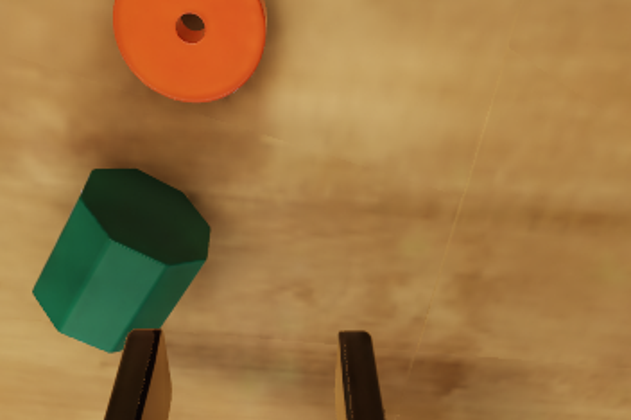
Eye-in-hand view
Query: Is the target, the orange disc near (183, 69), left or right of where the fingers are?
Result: left
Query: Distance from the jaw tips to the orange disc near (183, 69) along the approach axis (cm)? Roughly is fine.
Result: 6
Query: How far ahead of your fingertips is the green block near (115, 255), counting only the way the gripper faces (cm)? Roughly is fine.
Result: 3
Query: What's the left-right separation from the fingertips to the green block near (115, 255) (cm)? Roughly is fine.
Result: left: 4
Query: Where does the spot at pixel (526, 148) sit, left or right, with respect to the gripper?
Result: right
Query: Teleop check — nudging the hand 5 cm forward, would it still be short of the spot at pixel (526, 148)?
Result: Yep
